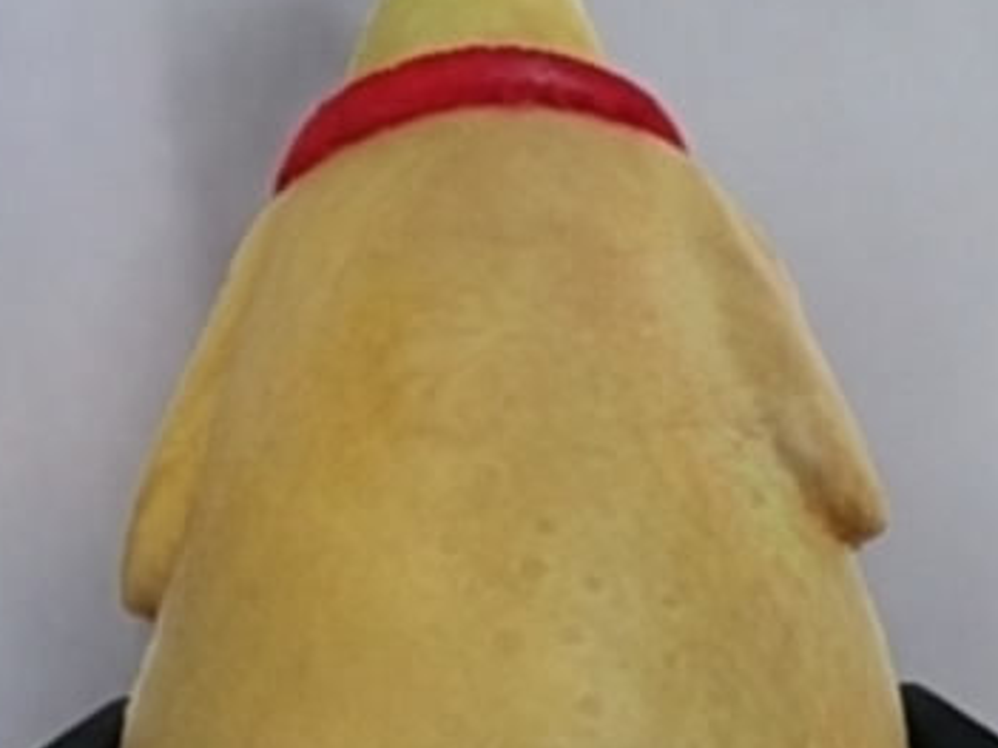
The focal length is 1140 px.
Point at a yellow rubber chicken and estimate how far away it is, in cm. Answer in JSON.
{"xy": [467, 388], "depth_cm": 9.4}
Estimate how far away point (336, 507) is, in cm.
9.0
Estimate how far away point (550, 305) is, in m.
0.100
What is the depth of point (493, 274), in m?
0.102
